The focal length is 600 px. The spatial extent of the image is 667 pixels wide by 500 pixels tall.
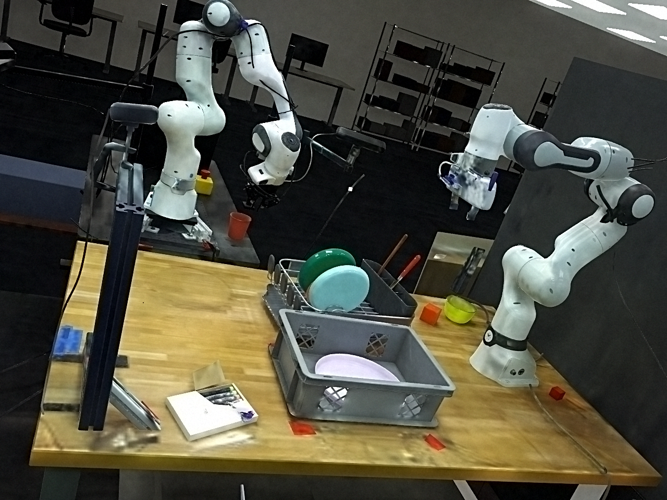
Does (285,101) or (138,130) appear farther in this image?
(138,130)

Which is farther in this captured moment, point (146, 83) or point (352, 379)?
point (146, 83)

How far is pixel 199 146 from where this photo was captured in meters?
2.640

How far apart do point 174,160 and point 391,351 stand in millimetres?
934

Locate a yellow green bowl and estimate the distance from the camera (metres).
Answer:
(460, 312), 2.104 metres

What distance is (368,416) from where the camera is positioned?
4.696 feet

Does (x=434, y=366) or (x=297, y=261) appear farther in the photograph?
(x=297, y=261)

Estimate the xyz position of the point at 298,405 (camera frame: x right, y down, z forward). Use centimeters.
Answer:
(-7.9, 35.1, 136.2)

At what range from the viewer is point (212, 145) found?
8.702ft

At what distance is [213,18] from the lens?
5.956 ft

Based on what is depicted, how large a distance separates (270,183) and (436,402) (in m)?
0.931

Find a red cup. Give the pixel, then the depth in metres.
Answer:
[235,233], 2.195 metres

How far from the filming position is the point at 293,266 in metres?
1.903

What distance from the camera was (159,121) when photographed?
1.879m

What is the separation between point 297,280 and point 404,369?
18.16 inches

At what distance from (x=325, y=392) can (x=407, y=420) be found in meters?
0.210

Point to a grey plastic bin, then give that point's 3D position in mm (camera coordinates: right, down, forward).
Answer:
(305, 392), at (-63, 319, 1345)

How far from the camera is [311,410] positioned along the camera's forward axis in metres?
1.375

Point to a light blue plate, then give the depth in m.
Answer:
(346,292), 1.750 m

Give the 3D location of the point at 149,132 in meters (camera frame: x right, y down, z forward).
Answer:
(-0.775, -0.494, 2.540)

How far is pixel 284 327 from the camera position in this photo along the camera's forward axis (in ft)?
4.971
